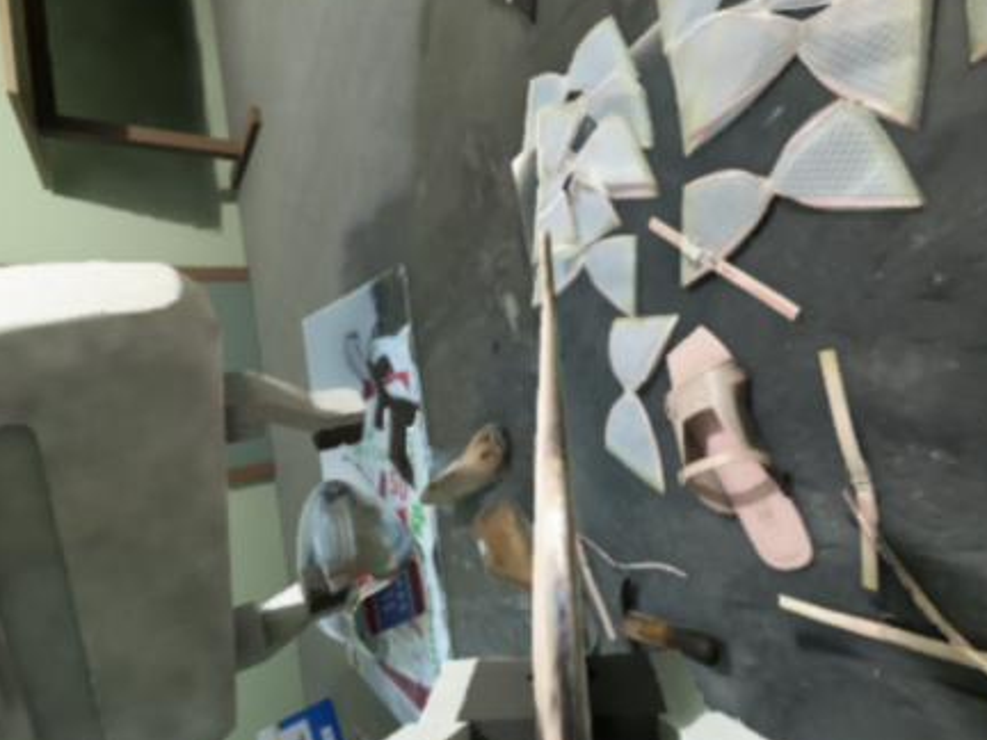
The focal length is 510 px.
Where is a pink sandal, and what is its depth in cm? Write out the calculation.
Location: (736, 473)
Edges: (680, 345), (765, 561)
Span in pixels = √((765 − 680)² + (561 − 345)²) = 232 px
Physical span ≈ 23.7 cm
Depth = focal length × physical span ÷ span in pixels = 510 × 23.7 ÷ 232 = 52.1 cm
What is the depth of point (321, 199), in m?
1.546
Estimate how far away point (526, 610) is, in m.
0.874
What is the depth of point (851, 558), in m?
0.454
